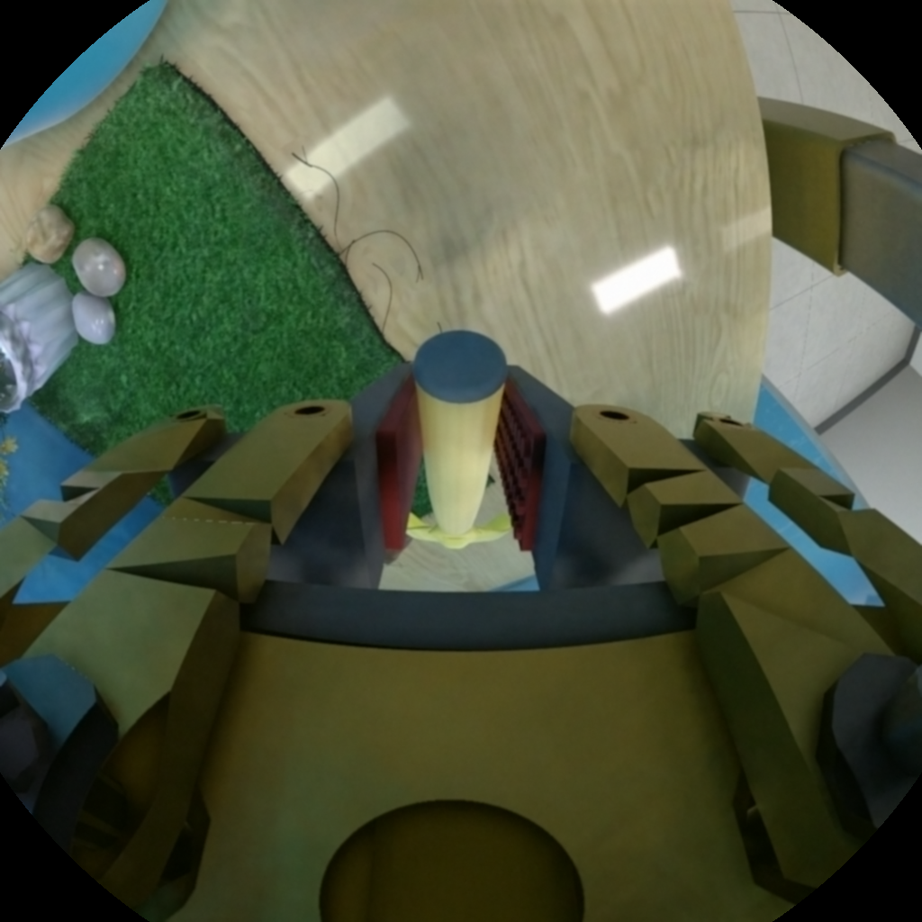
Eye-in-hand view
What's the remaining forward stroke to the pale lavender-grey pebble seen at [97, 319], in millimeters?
89 millimeters.
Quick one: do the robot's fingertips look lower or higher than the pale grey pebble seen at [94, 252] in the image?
Lower.
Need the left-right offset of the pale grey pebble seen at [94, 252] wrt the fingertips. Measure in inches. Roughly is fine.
9 inches left.
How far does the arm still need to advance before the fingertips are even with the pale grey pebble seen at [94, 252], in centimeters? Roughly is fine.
8 centimeters.
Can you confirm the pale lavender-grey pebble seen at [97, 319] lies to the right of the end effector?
No.
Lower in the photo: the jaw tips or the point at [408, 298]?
The jaw tips.
